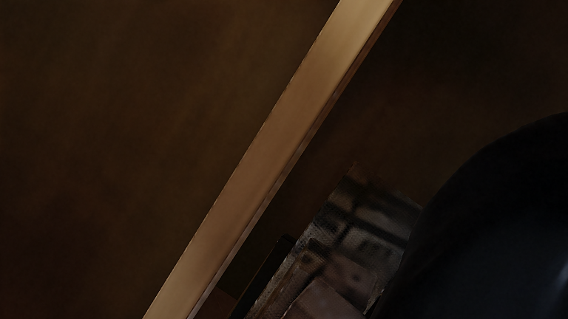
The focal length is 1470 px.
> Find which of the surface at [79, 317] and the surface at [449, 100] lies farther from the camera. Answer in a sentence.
Between the surface at [449, 100] and the surface at [79, 317], the one that lies farther from the camera is the surface at [79, 317].
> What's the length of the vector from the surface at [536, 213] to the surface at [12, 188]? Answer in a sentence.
Going straight from the surface at [536, 213] to the surface at [12, 188] covers 0.71 m.
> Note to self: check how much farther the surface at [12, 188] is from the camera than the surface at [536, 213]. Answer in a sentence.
Subtracting the depth of the surface at [536, 213] from that of the surface at [12, 188] gives 0.55 m.
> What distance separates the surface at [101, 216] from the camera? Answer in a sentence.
From where the picture was taken, the surface at [101, 216] is about 1.50 m away.
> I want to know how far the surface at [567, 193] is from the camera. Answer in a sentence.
The surface at [567, 193] sits 0.98 m from the camera.
